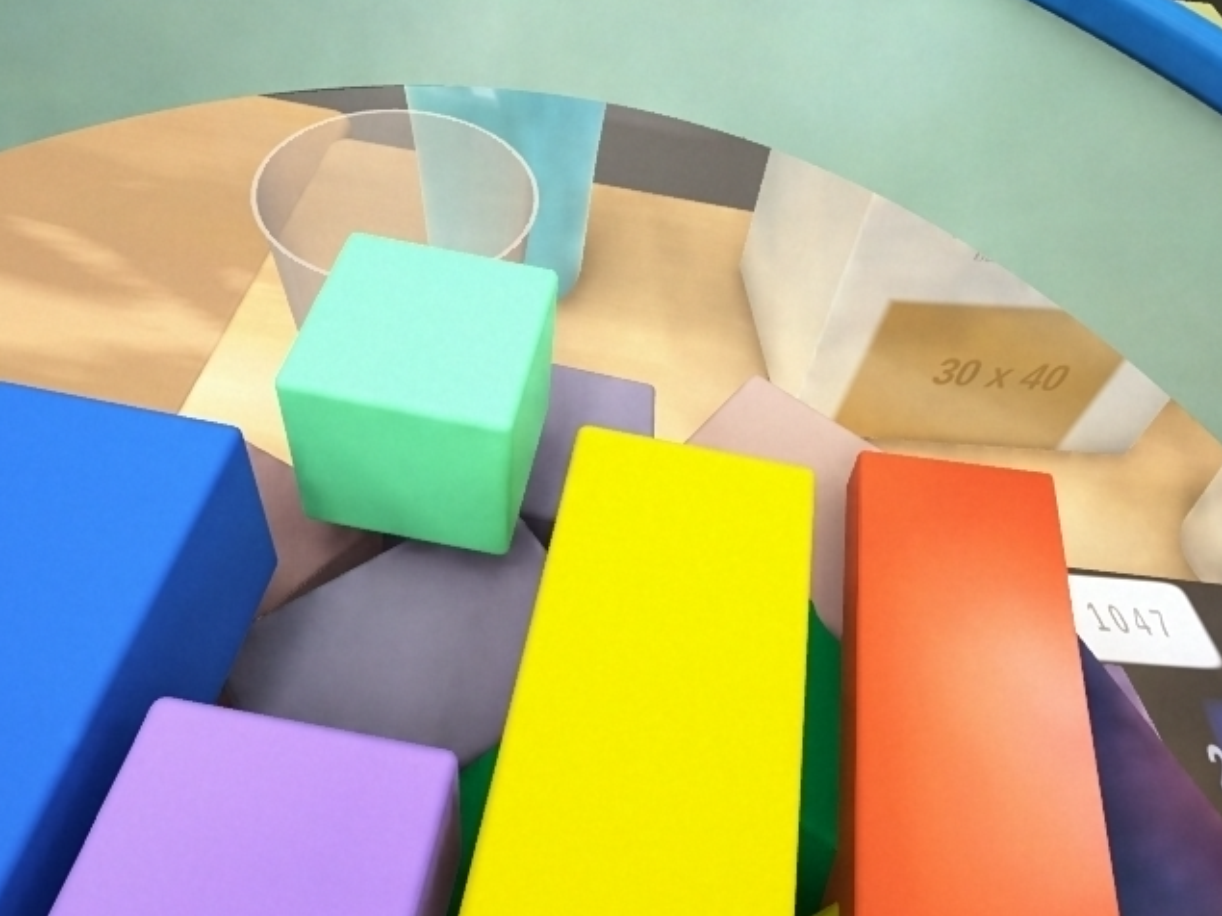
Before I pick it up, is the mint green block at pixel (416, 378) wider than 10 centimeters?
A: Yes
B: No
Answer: B
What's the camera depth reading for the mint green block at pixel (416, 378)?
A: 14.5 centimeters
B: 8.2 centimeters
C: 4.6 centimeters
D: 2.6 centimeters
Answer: A
